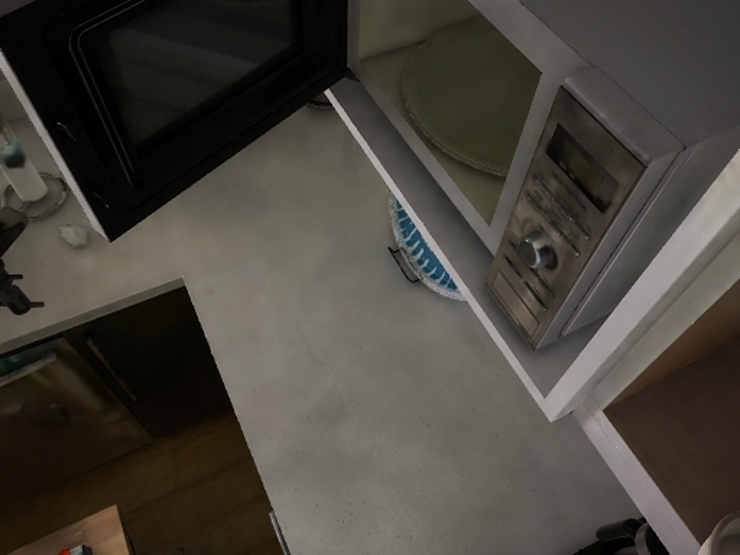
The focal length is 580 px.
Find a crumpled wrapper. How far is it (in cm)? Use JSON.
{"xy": [78, 237], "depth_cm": 124.7}
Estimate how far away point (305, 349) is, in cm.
114.5
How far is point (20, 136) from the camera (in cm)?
143.7
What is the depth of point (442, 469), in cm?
102.6
